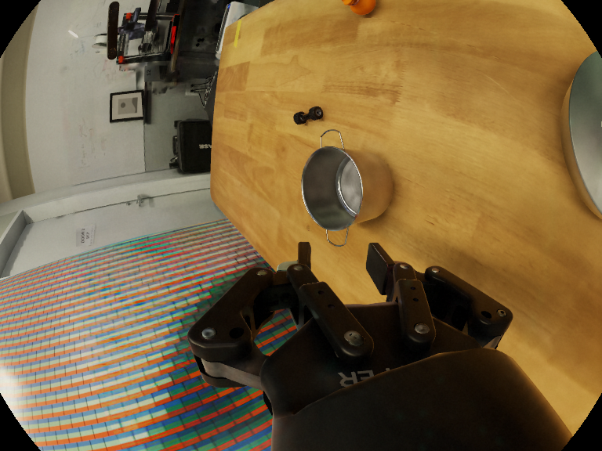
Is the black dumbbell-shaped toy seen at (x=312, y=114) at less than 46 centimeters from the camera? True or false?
true
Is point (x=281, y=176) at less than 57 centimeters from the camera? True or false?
true
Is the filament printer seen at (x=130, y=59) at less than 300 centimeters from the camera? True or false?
true
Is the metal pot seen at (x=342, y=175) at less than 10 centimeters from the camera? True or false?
false
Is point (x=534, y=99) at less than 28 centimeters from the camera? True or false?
true
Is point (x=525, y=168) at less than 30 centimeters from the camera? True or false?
true
